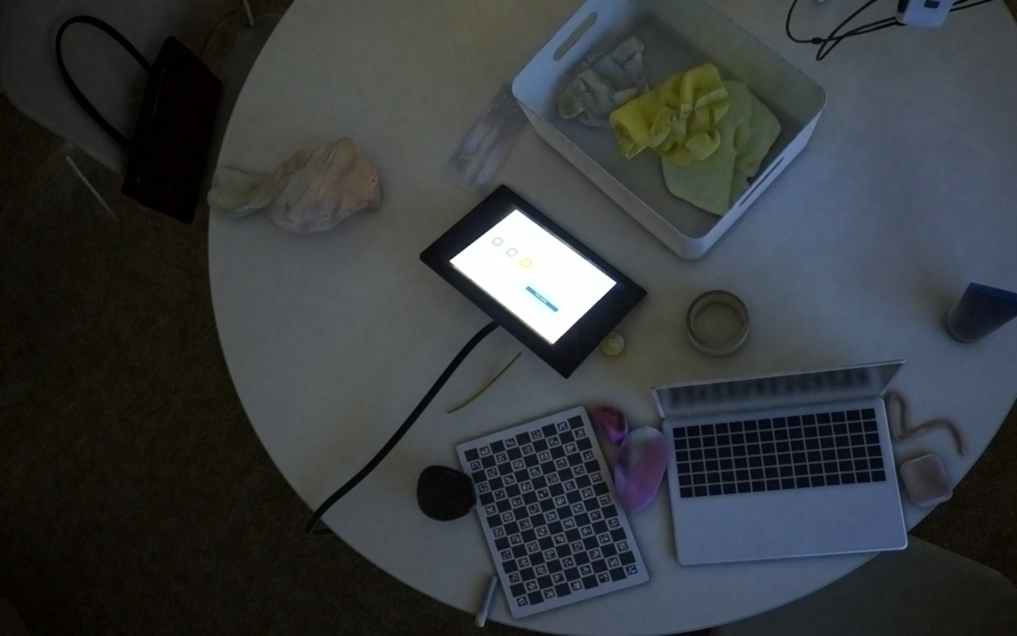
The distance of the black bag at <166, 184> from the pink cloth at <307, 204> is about 0.49 m.
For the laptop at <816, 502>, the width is 0.32 m.
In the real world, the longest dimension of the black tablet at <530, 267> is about 0.30 m.
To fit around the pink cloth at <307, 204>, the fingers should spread 0.18 m.
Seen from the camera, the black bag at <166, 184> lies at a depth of 1.87 m.
